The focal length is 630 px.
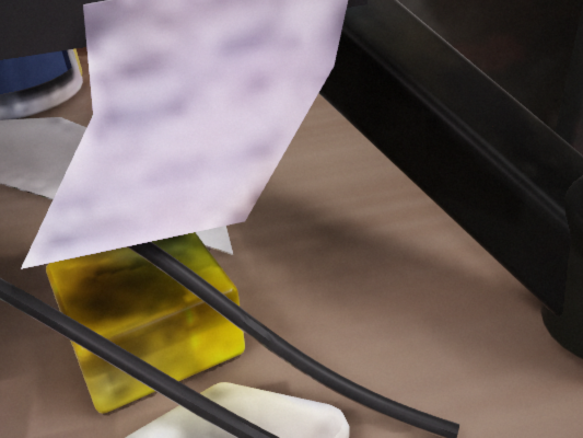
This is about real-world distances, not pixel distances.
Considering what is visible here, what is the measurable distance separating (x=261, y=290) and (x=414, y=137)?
0.097 meters

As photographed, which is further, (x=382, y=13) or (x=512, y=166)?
(x=382, y=13)

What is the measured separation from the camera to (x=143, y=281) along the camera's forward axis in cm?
23.3

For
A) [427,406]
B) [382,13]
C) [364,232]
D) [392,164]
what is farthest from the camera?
[392,164]

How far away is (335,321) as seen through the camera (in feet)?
0.859

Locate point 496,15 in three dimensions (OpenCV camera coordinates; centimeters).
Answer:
(24.3, -24.1, 74.6)

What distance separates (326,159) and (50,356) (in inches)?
7.52

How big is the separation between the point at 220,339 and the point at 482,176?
0.113m

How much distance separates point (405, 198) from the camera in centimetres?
33.4

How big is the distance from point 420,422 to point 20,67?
35.2 centimetres

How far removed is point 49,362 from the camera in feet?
0.821

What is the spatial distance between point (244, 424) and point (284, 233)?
0.452ft

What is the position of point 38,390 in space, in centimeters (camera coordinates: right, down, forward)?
(-9.7, 6.6, 23.9)

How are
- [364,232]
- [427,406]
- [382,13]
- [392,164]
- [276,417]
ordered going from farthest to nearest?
[392,164], [364,232], [382,13], [427,406], [276,417]

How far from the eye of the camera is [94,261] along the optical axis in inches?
9.64

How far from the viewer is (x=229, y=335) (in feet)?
0.779

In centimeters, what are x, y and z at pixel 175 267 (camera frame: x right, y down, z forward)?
(-3.9, 1.6, 20.9)

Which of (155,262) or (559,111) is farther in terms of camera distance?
(559,111)

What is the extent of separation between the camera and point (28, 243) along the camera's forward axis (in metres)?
0.317

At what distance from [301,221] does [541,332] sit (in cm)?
12.6

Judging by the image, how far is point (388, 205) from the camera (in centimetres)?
33.0

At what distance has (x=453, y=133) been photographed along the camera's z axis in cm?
22.3

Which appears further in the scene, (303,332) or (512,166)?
(303,332)
